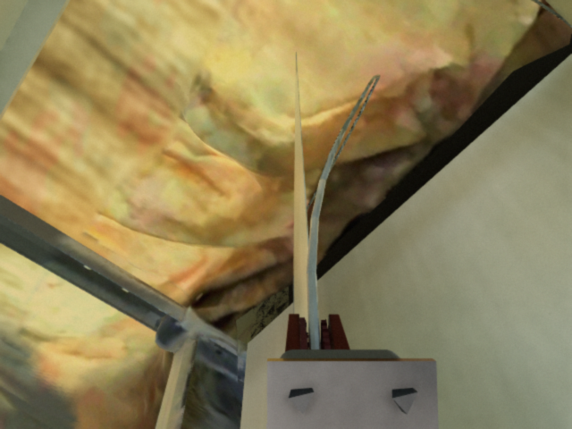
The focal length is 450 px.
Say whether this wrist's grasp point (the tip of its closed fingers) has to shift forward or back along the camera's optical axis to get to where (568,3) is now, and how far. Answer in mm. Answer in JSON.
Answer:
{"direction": "forward", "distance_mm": 236}

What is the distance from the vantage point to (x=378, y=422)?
71 mm

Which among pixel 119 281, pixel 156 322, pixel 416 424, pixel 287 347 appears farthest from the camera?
pixel 156 322

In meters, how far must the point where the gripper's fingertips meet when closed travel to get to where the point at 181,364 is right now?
0.47

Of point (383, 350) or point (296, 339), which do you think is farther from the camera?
point (296, 339)

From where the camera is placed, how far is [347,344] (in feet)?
0.50

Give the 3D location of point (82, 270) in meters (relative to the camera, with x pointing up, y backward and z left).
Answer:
(-0.078, -0.630, 0.283)

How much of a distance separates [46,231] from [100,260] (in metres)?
0.08

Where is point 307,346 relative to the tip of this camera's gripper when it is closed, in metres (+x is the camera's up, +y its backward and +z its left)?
(0.004, 0.020, 0.003)

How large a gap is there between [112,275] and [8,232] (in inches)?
5.58

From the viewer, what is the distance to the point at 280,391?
0.235 feet

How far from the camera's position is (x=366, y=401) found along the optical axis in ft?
0.23

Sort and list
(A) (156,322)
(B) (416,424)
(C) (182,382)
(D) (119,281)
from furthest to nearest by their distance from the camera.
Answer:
(A) (156,322) → (D) (119,281) → (C) (182,382) → (B) (416,424)

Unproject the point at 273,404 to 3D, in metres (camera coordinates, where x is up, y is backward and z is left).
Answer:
(-0.030, -0.072, 0.002)

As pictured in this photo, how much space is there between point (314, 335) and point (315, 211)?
0.07 m

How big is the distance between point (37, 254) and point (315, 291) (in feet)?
1.79

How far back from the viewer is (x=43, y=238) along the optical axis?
572 mm

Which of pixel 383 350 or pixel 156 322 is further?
pixel 156 322

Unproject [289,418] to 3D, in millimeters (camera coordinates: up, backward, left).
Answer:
(-32, -71, 0)

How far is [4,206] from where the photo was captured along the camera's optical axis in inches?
22.20

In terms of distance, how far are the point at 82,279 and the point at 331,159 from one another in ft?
1.60

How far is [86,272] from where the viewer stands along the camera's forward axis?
631 mm

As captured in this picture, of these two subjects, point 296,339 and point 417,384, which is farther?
point 296,339

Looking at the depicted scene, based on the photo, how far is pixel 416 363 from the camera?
2.84 inches

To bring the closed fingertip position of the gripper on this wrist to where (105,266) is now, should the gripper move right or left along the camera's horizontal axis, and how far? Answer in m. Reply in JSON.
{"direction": "left", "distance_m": 0.255}

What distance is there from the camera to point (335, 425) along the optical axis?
7.1 centimetres
